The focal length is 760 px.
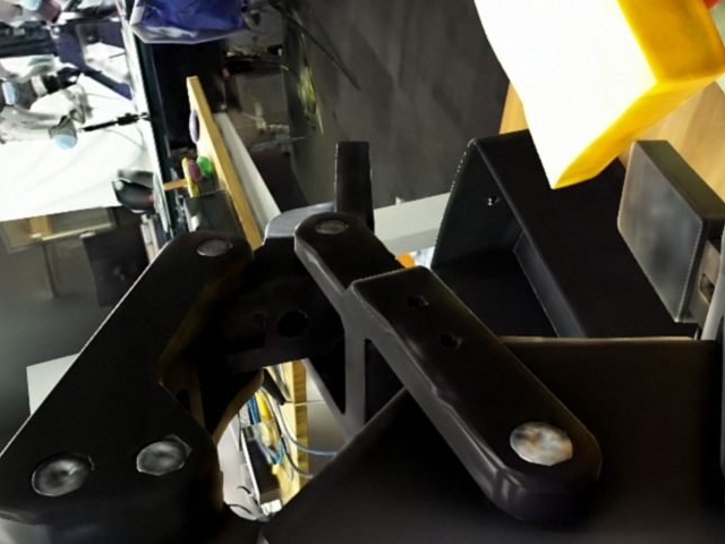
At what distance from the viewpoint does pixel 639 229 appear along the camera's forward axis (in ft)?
0.521

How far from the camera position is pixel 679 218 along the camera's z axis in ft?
0.459

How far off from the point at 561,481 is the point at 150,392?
0.154 feet

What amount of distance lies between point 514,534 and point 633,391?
28 millimetres

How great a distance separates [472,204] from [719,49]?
249 mm

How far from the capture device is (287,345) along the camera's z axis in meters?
0.125

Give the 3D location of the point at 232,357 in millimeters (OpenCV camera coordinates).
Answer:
(-21, 14, 122)

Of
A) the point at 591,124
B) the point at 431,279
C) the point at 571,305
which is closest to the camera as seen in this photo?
the point at 431,279

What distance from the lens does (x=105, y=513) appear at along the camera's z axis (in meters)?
0.075

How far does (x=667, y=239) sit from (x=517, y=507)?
0.087 metres

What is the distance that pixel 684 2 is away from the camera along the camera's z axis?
0.207 metres

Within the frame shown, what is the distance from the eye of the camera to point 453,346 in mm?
92

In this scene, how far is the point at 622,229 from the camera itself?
0.170 meters

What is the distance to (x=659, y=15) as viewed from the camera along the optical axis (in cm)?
20.7

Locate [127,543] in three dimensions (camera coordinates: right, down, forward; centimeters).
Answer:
(-2.4, 2.8, 7.8)

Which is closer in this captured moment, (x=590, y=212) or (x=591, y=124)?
(x=591, y=124)

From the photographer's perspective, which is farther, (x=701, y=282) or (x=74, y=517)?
(x=701, y=282)
